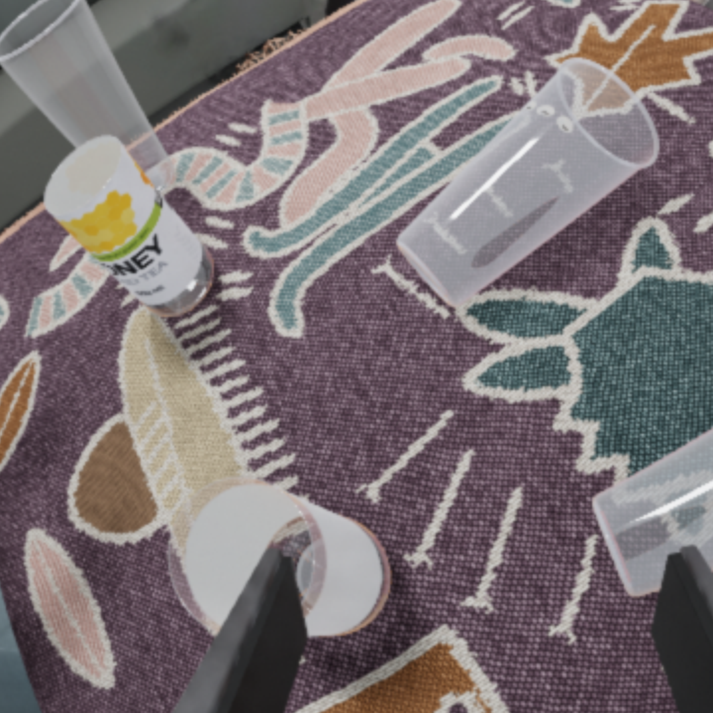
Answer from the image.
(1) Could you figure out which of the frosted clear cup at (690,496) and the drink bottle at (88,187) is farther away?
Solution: the drink bottle
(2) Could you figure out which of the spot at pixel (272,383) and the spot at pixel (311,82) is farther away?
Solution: the spot at pixel (311,82)
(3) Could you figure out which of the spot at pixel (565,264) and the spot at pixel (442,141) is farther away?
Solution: the spot at pixel (442,141)
